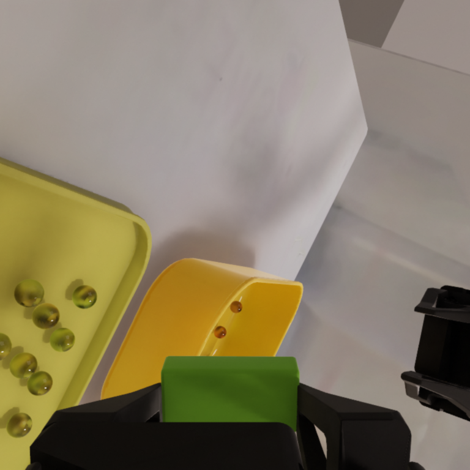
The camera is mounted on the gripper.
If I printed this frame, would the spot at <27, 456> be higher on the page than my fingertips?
No.
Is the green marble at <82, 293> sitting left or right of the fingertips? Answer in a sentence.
The side of the gripper that the green marble at <82, 293> is on is the left.
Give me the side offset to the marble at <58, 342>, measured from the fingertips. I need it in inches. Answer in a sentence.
To be in line with the marble at <58, 342>, the fingertips should slide 3.6 in left.
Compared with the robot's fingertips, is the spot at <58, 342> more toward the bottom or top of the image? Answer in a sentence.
The spot at <58, 342> is closer to the top edge than the robot's fingertips.
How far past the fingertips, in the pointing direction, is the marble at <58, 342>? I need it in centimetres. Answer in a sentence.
Along the gripper's pointing direction, the marble at <58, 342> lies ahead of the fingertips by 4.4 cm.
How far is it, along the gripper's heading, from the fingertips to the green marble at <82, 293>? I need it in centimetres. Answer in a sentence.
In the gripper's forward direction, the gap from the tips to the green marble at <82, 293> measures 4.9 cm.
